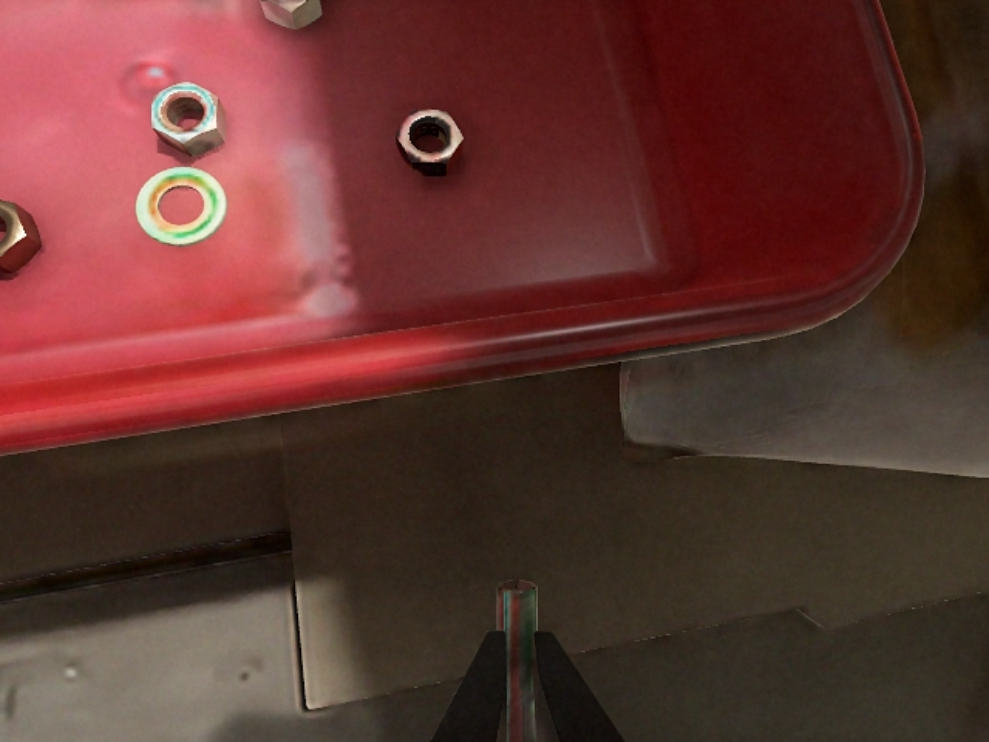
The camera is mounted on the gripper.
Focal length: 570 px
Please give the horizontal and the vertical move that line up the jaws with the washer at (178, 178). 6.6 centimetres left, 9.8 centimetres up
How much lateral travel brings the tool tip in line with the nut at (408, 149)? 2.1 centimetres left
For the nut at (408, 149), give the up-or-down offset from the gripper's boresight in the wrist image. 10.4 centimetres up
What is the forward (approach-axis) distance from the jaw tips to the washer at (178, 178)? 1.6 centimetres
